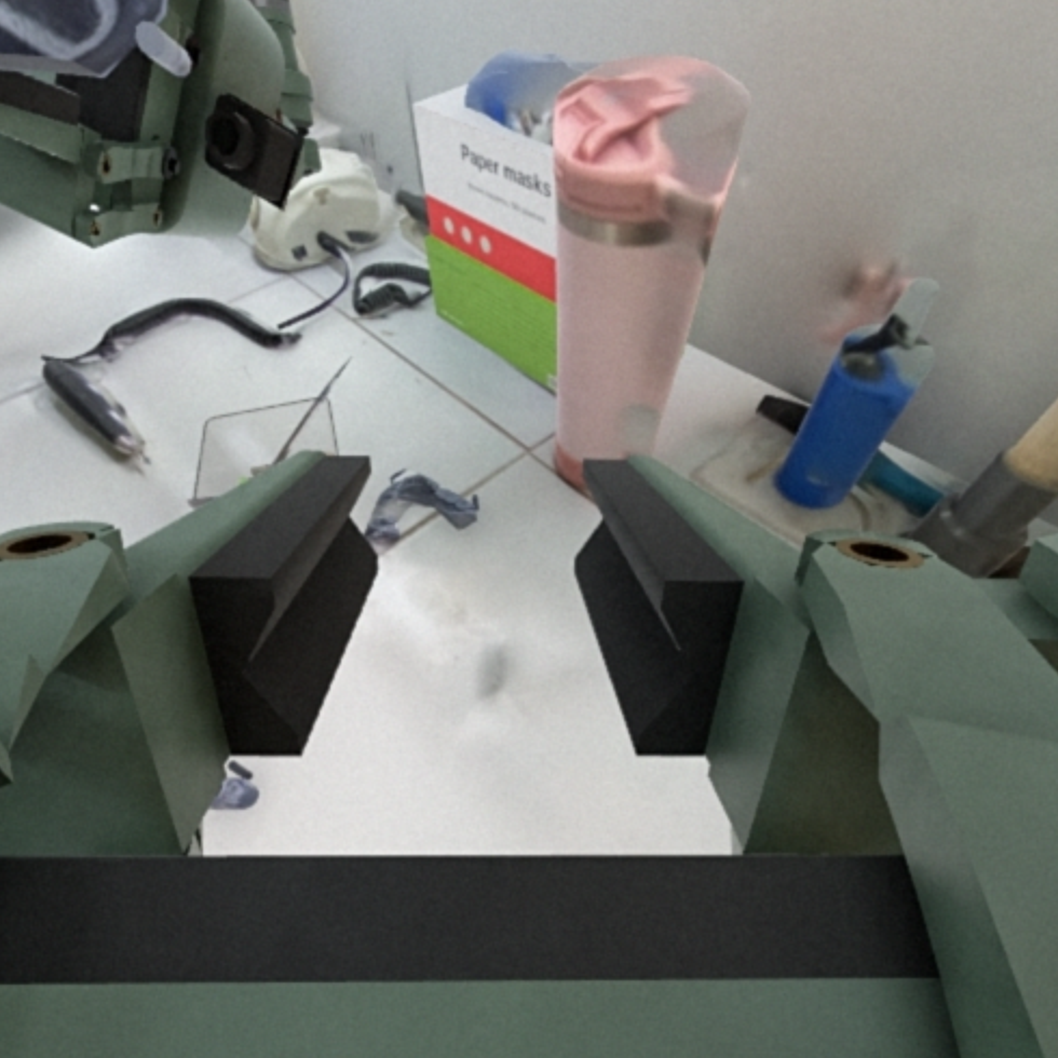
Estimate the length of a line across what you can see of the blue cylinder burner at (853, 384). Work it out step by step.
Physical size ≈ 5.0 cm
Edges: (829, 368), (900, 414)
Size in the image = sqrt((900 - 829)^2 + (414 - 368)^2) = 85 px
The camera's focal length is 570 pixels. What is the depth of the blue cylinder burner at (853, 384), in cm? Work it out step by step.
Depth = focal length * physical size / size in the image = 570 * 5.0 / 85 = 33.5 cm
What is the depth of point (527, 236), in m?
0.429
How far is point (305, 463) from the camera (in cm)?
8.8
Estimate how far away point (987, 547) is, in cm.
34.0
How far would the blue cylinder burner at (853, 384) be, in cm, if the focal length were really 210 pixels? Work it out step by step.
Depth = focal length * physical size / size in the image = 210 * 5.0 / 85 = 12.4 cm
